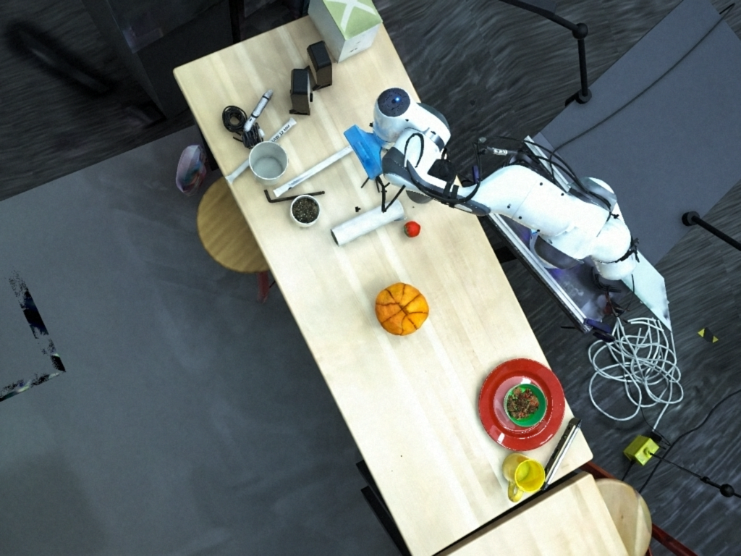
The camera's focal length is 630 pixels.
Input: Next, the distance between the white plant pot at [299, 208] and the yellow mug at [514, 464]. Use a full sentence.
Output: The distance of the white plant pot at [299, 208] from the yellow mug at [514, 464] is about 0.90 m.
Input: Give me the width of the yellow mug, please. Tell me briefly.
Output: The width of the yellow mug is 0.10 m.
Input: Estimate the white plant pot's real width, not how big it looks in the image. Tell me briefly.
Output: Width-wise, the white plant pot comes in at 0.08 m.
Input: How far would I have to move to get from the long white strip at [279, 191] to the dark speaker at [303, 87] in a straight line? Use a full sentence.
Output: The dark speaker at [303, 87] lies at a distance from the long white strip at [279, 191] of about 0.28 m.
